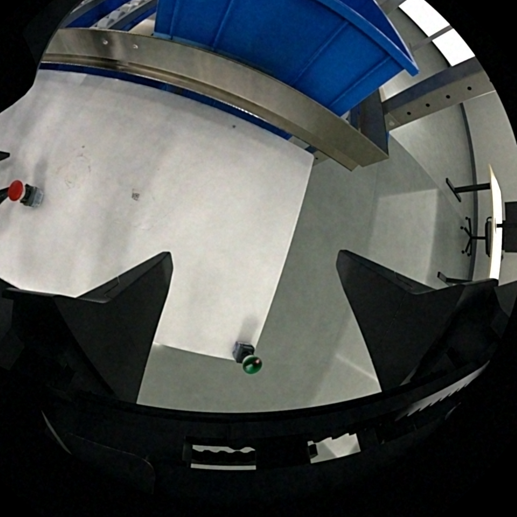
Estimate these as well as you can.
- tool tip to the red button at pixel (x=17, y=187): 443 mm
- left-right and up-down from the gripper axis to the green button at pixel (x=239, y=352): 9 mm left, 325 mm down
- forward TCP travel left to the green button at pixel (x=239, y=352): 186 mm
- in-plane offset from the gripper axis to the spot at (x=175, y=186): 131 mm left, 27 mm down
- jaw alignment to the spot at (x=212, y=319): 62 mm left, 275 mm down
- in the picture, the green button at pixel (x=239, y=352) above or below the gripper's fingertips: below
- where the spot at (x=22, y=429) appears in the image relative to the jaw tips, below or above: below
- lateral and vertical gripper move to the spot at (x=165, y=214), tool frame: 149 mm left, 75 mm down
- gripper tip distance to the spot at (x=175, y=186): 359 mm
